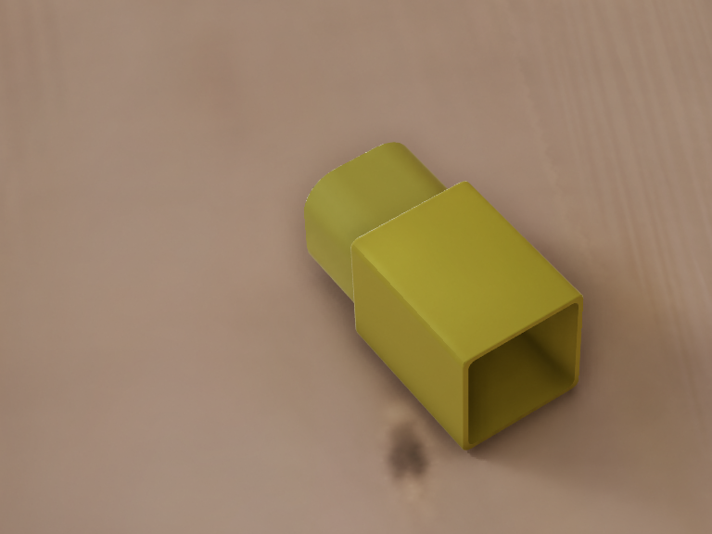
What's the additional depth of pixel (x=232, y=96) compared with the hollow yellow block at (x=440, y=291), in inches?
Answer: 3.3 inches.
Give me the range from the camera to pixel (x=131, y=250). I need it in inches.
Answer: 20.6 inches.
For this image, determine the depth of pixel (x=182, y=27). I need it in inches.
Answer: 22.5 inches.
Based on this photo, what's the distance between pixel (x=149, y=421) and the hollow yellow block at (x=440, y=291), in inches?
Answer: 2.8 inches.
distance from camera to pixel (x=565, y=234), in inches?
Answer: 20.5 inches.
Pixel (x=198, y=414) to pixel (x=182, y=27), how far, in inches?
Answer: 4.8 inches.
Along the viewing direction, how far away is pixel (x=198, y=414), in inches?
Answer: 19.4 inches.
